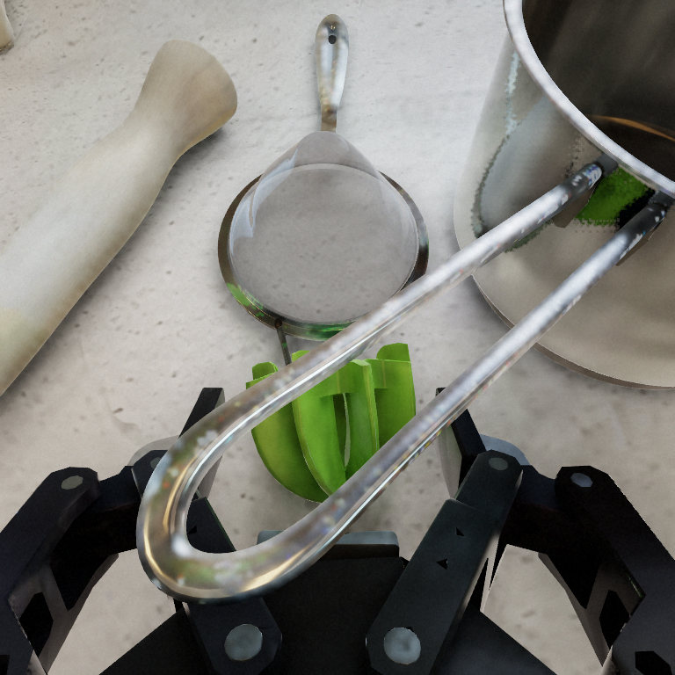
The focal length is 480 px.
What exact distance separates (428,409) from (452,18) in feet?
1.059

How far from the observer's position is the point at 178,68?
0.225 metres

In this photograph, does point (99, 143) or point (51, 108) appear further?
point (51, 108)

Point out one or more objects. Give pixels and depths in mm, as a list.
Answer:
- steel saucepan [581, 71]: 237 mm
- conical kitchen utensil [314, 274]: 189 mm
- wooden pounder [111, 173]: 202 mm

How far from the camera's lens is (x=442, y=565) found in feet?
0.303

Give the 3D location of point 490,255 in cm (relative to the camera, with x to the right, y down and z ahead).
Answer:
(3.4, -1.8, 10.8)

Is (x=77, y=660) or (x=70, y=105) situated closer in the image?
(x=77, y=660)

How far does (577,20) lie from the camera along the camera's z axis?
0.211 metres

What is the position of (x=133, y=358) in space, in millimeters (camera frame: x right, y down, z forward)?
(-88, 9, 207)

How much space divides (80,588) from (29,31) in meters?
0.343

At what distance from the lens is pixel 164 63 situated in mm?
226

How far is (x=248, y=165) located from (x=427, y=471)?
0.179 meters

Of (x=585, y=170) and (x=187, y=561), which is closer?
(x=187, y=561)

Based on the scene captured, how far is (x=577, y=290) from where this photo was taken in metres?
0.103

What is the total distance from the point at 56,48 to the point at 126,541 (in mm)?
313

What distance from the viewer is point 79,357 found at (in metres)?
0.207

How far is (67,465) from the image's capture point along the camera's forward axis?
187mm

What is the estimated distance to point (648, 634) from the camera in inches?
3.23
